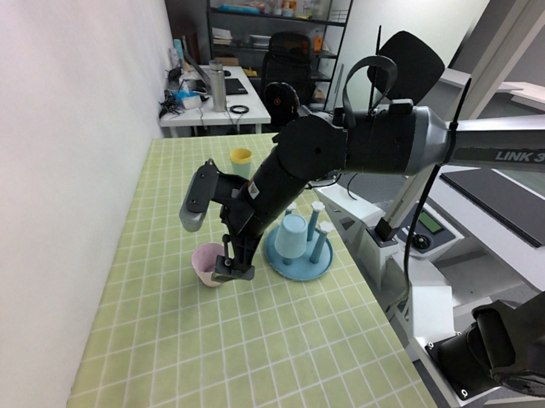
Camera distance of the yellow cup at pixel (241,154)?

I'd say 75.7 cm.

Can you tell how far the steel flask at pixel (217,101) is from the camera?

120.0 cm.

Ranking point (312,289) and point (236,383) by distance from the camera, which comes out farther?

My answer is point (312,289).

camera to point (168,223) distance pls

The depth is 60.4 cm.

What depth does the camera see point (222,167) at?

I'd say 82.7 cm.

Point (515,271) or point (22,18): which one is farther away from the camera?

That's point (515,271).

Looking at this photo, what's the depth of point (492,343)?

The camera is 29.7 cm from point (492,343).

